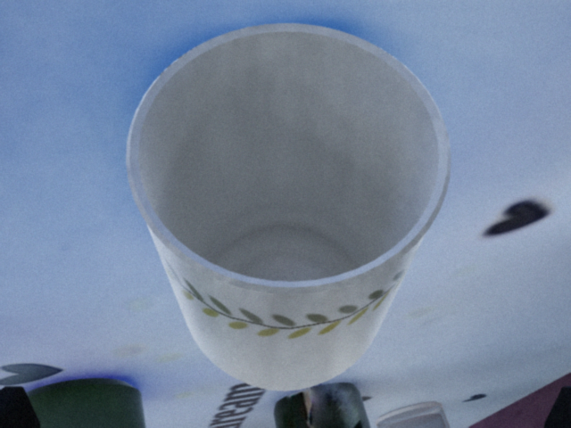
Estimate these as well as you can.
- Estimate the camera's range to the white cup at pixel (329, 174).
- about 18.7 cm
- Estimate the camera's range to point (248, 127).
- about 16.9 cm
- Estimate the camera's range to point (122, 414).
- about 31.7 cm
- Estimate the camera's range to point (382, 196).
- about 17.2 cm
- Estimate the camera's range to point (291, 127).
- about 17.2 cm
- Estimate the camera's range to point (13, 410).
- about 10.7 cm
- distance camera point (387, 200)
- about 17.0 cm
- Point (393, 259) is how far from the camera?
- about 11.5 cm
